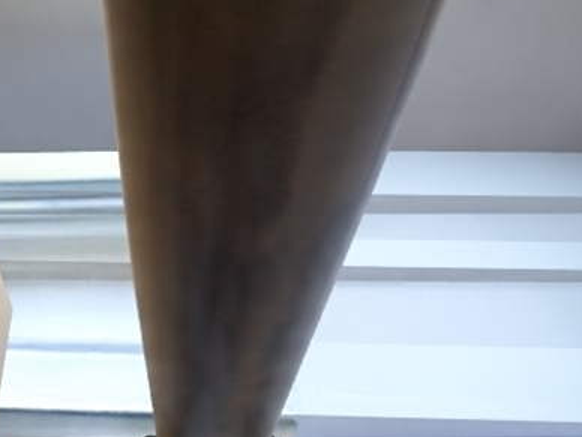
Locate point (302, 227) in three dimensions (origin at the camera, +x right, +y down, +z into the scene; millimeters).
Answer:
(1, 1, 132)

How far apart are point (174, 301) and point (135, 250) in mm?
11

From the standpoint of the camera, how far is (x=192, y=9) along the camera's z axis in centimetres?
9.2

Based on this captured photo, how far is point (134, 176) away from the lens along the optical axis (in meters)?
0.128

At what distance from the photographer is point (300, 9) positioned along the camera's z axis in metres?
0.092

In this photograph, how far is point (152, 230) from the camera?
0.137 m

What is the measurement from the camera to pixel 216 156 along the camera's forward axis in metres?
0.115

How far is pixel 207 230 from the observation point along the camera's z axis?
13.2cm

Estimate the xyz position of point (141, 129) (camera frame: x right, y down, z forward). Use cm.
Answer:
(-1.5, -0.9, 11.6)

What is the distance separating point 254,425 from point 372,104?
0.122m

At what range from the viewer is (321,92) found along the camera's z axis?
4.10 inches

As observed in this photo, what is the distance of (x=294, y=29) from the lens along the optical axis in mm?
94

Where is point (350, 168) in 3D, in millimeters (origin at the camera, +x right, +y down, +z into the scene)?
(6, -5, 121)

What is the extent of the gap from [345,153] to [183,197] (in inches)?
0.75

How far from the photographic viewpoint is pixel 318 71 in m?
0.101
